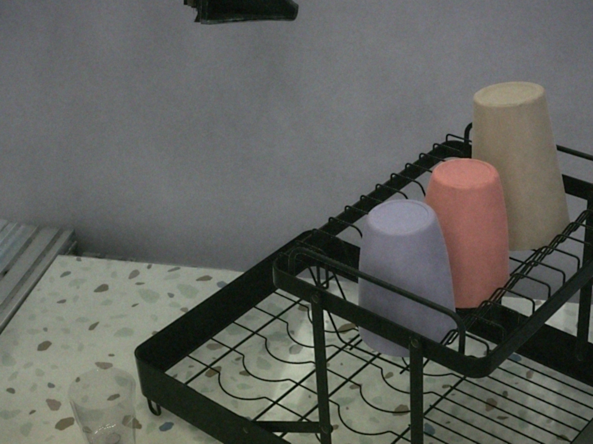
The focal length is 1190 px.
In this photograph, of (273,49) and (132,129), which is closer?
(273,49)

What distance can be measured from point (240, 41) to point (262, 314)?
304 mm

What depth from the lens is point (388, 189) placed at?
1.062m

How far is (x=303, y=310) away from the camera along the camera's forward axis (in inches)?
52.23

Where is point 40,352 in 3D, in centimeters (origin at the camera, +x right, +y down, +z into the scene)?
(-27.8, 14.1, 128.4)

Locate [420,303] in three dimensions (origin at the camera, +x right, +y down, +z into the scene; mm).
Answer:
(91, 60, 865)

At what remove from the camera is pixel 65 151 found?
4.714 ft

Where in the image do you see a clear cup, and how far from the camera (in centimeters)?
[99, 418], 109.1 centimeters

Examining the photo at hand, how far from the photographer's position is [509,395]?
1186 mm

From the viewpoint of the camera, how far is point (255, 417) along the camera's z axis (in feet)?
3.731

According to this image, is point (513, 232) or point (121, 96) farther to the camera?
point (121, 96)

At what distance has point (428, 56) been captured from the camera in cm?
124.8

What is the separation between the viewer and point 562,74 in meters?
1.220

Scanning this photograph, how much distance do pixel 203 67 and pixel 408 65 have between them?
9.16 inches

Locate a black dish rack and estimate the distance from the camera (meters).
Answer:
(518,335), 0.875 meters

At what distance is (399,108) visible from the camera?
1.289m

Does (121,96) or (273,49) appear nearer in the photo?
(273,49)

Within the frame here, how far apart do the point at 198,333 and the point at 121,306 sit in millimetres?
154

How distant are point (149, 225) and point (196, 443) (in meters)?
0.387
